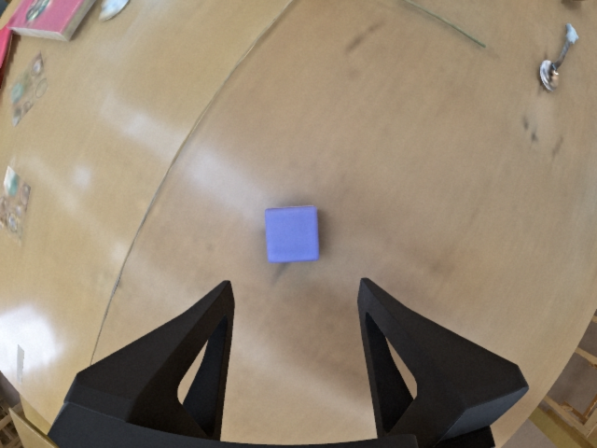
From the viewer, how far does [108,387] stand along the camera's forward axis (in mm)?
40

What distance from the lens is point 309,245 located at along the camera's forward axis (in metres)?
0.151

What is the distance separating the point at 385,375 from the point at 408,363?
3.2 centimetres

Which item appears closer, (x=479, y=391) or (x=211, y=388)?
(x=479, y=391)

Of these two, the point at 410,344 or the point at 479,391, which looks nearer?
the point at 479,391

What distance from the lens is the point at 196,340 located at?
71 mm

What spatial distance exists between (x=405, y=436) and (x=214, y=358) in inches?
3.08

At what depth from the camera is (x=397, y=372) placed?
89 millimetres

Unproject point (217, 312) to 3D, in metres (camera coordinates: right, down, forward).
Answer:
(-0.028, 0.031, 0.092)

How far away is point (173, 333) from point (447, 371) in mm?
67

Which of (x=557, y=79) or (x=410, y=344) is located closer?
(x=410, y=344)

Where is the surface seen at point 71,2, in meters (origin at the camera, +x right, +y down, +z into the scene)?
(-0.212, -0.207, 0.139)

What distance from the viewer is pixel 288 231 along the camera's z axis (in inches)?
5.93

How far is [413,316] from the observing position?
0.242 feet

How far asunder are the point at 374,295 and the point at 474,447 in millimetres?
60

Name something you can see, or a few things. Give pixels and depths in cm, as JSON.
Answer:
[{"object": "silver spoon", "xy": [550, 75], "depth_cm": 16.5}, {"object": "purple block", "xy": [297, 237], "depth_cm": 15.1}]

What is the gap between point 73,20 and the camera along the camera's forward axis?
14.9 cm

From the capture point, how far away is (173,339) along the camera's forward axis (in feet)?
0.206
